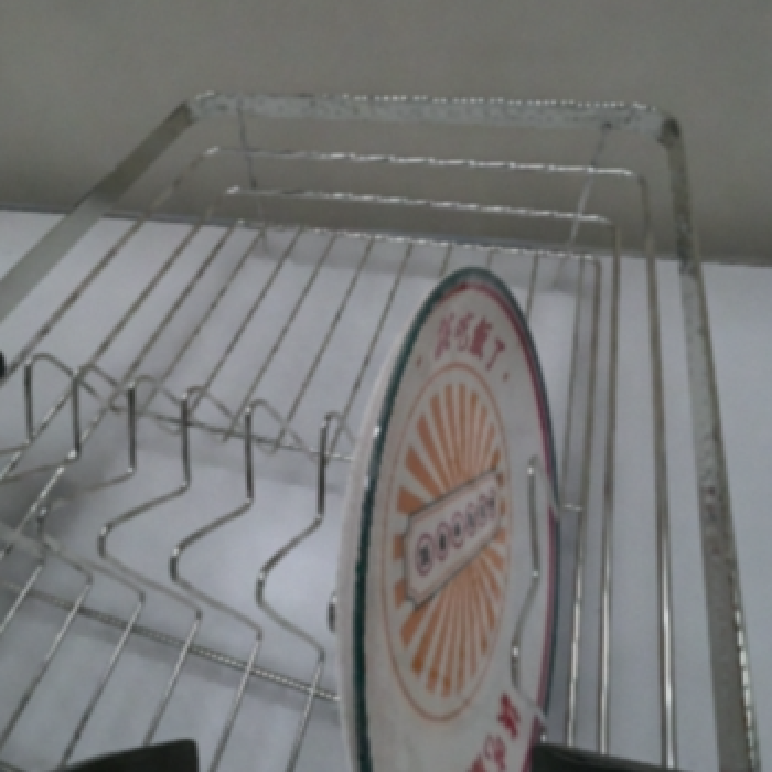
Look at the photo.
What left/right and up/down correction puts point (365,570) dead ahead of the jaws? -> Right by 0.2 cm / up by 2.1 cm.
